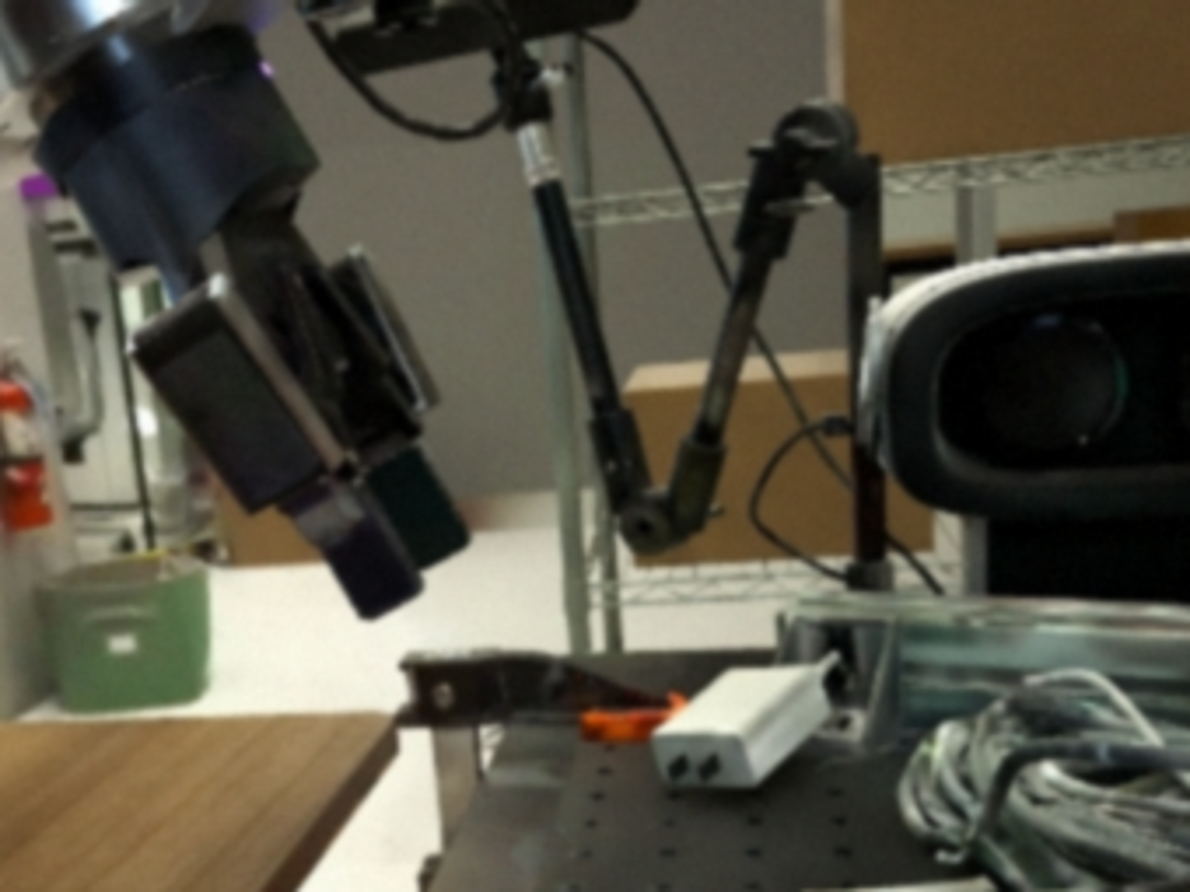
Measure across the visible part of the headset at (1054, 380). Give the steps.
Real span ≈ 9.4 cm
Opposite edges: (1050, 252), (1059, 517)
Apparent span = √((1059 − 1050)² + (517 − 252)²) = 265 px
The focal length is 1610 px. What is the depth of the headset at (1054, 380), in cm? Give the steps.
Distance = focal length × real span ÷ apparent span = 1610 × 9.4 ÷ 265 = 57.1 cm
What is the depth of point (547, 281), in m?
1.663
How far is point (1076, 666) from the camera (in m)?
0.536
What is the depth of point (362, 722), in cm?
70.3
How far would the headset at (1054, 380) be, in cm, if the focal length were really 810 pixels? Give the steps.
Distance = focal length × real span ÷ apparent span = 810 × 9.4 ÷ 265 = 28.7 cm
